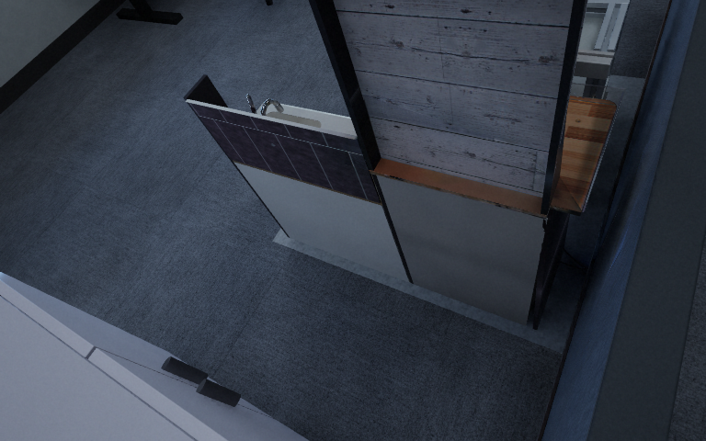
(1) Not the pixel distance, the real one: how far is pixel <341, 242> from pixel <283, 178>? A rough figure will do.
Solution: 0.3 m
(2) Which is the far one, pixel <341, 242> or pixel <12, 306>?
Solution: Pixel <341, 242>
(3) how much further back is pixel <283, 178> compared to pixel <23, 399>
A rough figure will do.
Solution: 0.5 m
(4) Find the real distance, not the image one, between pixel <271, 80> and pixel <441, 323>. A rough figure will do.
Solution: 1.5 m
